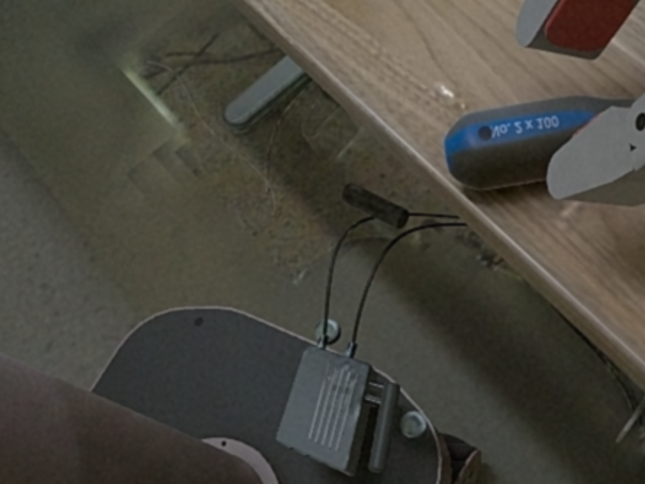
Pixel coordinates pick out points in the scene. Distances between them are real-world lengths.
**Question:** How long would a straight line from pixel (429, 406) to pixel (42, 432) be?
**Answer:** about 72.7 cm

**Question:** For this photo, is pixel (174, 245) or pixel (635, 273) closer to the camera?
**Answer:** pixel (635, 273)

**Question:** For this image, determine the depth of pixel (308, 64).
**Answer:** about 40.6 cm

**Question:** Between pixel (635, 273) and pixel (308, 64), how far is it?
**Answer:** about 20.1 cm

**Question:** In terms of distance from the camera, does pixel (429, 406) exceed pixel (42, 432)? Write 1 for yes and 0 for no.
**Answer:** 1

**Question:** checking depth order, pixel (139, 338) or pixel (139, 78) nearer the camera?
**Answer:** pixel (139, 338)

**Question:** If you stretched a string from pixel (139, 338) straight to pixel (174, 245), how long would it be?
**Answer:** about 37.5 cm

